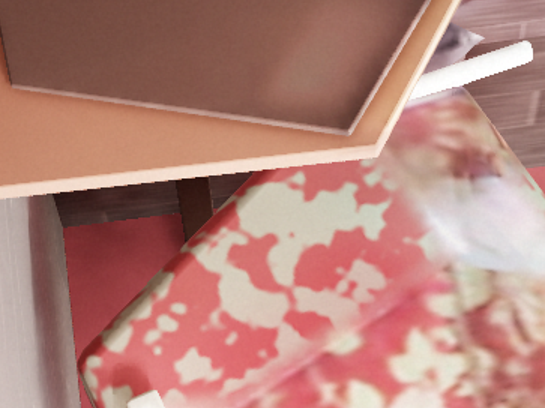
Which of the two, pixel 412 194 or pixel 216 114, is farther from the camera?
pixel 412 194

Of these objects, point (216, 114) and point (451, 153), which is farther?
point (451, 153)

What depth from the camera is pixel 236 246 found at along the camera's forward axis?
2.39 metres

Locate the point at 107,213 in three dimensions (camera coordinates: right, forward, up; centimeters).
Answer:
(-21.9, 299.9, -1.3)

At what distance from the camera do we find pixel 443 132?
2.43m

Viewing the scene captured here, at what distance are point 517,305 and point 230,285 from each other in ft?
0.99

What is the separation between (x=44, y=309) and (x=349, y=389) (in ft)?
1.35

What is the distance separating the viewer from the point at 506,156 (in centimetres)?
241.7

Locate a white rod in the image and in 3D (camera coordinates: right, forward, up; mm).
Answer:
(479, 69), at (224, 2444, 145)

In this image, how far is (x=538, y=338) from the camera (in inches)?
92.04

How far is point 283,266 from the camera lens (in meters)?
2.38

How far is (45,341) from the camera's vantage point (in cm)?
251.9

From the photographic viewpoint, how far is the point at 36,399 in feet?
7.59

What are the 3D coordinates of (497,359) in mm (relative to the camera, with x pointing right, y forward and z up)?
(233, 2331, -161)

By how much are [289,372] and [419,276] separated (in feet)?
0.56

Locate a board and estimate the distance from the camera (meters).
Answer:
[314, 21], 1.902 meters

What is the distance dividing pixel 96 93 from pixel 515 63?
70.0cm

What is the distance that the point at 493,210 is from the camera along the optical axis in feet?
7.85
